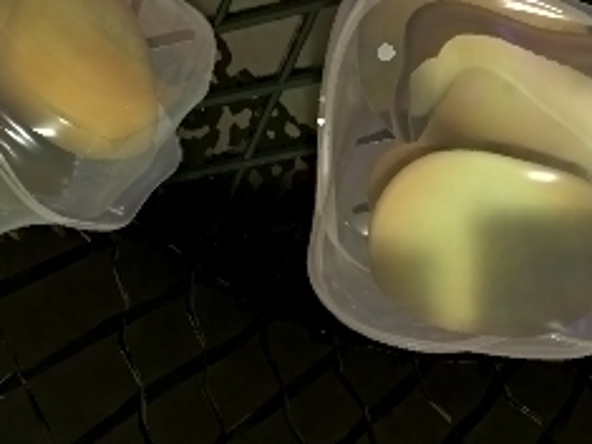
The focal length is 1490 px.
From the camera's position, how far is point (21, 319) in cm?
19.0

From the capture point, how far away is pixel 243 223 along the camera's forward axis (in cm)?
17.6

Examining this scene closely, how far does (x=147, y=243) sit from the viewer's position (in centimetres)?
18.2

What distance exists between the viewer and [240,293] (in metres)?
0.179
